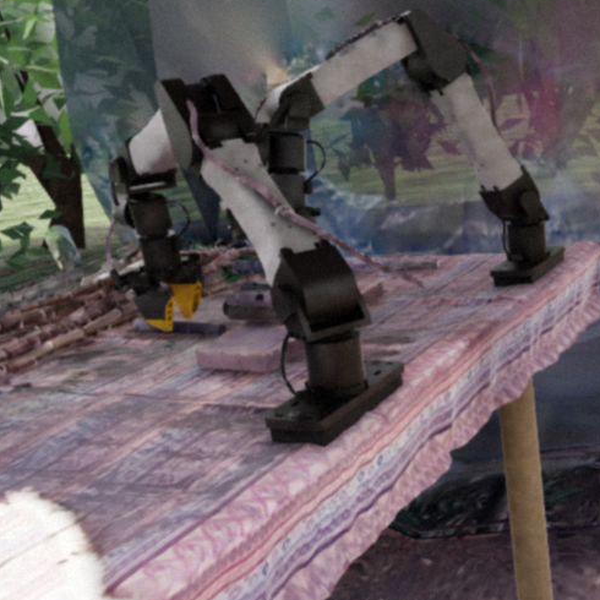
The distance from the camera to the point at [54, 228] is 250 cm.
The depth at the point at [30, 292] is 159 cm.
The real-world distance between the point at [574, 570] and the point at [394, 545] is approximately 48 cm.
The image puts the point at [599, 459] at a depth of 256 cm.
From the viewpoint, the point at [574, 570] is farther than the point at [214, 132] by approximately 97 cm.
In this photo, of the jointed stalk at [74, 292] and the point at [394, 545], the more distant one is the point at [394, 545].
